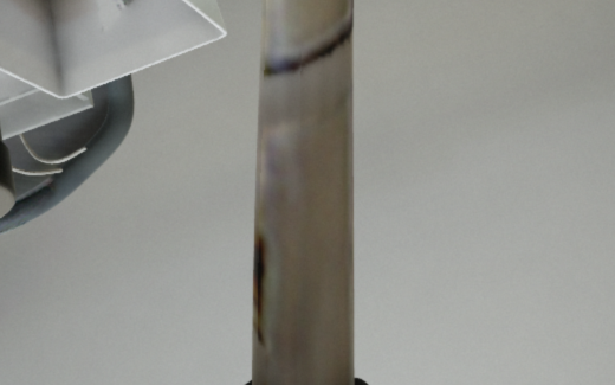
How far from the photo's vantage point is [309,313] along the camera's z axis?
0.10 m

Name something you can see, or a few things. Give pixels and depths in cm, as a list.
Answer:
- wooden brush handle (321, 91): 10.6 cm

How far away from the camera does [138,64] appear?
0.55m

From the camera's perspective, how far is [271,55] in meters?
0.11

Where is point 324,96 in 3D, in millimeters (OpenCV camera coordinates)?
(2, -10, 106)

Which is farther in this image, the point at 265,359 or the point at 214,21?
the point at 214,21

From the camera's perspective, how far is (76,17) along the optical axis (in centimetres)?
56.3

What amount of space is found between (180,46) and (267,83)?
44.2 cm

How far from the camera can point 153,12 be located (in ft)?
1.80

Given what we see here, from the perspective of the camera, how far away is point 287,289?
0.346 ft

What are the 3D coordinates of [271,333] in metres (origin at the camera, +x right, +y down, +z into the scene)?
(-0.004, 0.014, 0.106)

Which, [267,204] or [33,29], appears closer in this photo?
[267,204]

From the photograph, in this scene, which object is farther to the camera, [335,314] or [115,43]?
[115,43]

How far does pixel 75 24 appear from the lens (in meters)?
0.56

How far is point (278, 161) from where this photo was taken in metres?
0.11
